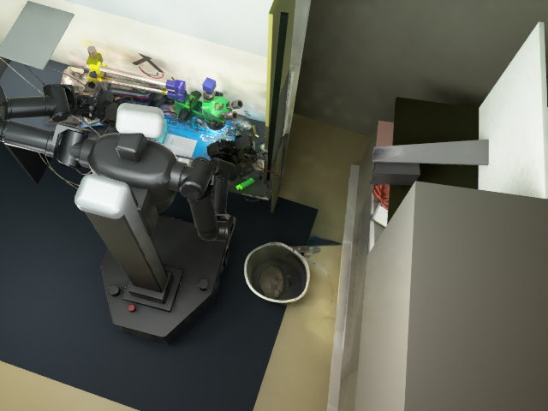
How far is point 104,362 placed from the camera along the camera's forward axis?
122.26 inches

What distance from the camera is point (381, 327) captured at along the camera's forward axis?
2.15m

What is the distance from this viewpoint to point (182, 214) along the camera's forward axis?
3.43 m

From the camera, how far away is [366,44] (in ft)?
9.59

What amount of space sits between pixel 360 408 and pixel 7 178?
236.7 cm

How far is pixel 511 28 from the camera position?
253.4 centimetres

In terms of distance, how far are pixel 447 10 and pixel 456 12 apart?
4.0cm

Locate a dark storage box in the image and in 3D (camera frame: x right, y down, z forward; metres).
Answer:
(404,170), at (0.541, -0.144, 2.495)

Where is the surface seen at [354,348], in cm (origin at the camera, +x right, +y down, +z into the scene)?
(36.0, 64.1, 271.2)

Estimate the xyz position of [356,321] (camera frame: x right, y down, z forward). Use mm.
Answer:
(376, 528, 2744)

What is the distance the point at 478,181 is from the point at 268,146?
94.8 cm

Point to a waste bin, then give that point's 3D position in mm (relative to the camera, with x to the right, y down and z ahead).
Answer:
(292, 264), at (101, 322, 3309)

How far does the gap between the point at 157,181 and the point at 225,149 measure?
17.55 inches

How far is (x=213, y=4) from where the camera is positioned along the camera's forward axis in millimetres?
2141

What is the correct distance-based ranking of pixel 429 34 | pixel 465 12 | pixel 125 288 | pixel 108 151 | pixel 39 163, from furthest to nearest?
pixel 39 163 → pixel 125 288 → pixel 429 34 → pixel 465 12 → pixel 108 151

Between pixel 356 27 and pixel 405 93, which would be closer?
pixel 356 27

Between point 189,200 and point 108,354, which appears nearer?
point 189,200

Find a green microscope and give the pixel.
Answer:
(172,86)

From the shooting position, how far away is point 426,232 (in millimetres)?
1871

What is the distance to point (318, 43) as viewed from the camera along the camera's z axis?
3027mm
